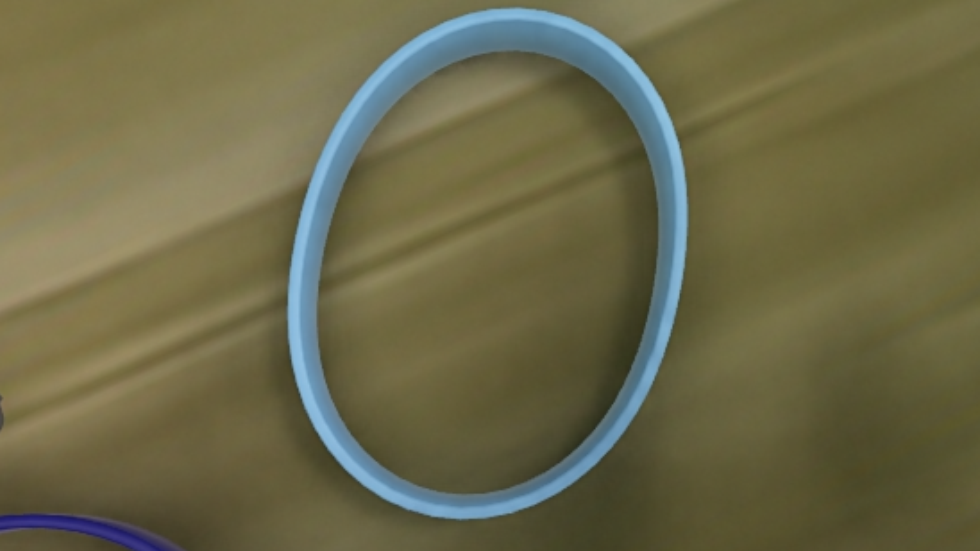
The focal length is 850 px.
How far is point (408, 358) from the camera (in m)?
0.129
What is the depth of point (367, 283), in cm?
12.9
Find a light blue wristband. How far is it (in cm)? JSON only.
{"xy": [637, 101], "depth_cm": 12.3}
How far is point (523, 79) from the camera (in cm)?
13.1
